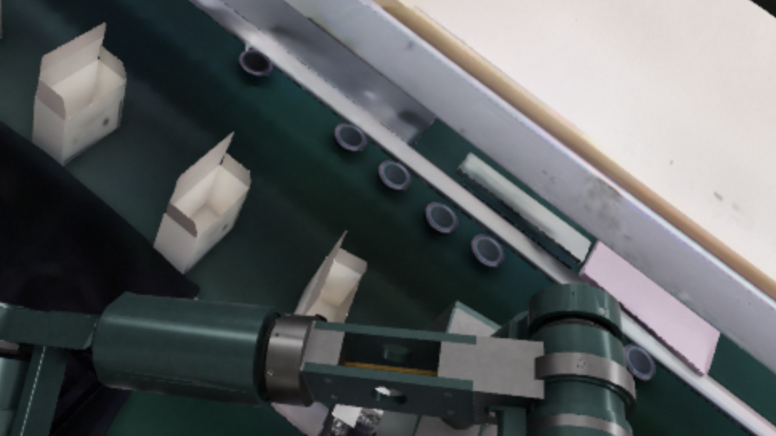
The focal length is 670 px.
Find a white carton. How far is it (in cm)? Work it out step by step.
Position in the image: (186, 231)
Opposite edges: (157, 251), (241, 166)
Apparent size = sqrt((241 - 157)^2 + (251 - 166)^2) = 120 px
True size ≈ 14.6 cm
Depth = focal length * true size / apparent size = 670 * 14.6 / 120 = 81.5 cm
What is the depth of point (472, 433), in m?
0.43
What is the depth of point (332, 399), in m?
0.35
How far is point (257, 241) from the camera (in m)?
0.89
